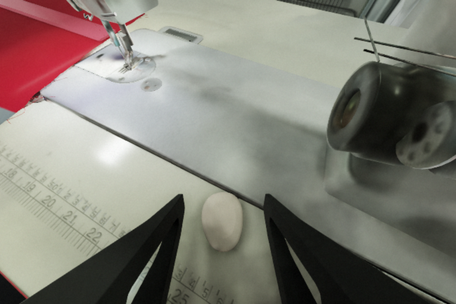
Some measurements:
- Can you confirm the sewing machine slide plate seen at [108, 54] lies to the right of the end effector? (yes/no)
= no
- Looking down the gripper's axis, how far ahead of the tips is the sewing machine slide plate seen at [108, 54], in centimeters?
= 18.3
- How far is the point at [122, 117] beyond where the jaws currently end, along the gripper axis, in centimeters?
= 8.6
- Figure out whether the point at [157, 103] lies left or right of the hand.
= left
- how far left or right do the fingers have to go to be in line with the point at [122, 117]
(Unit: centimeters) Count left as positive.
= +10.6
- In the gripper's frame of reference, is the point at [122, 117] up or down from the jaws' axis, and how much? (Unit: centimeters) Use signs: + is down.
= -3.4
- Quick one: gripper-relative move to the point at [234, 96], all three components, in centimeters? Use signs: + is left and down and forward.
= (-1.3, -5.0, +11.5)
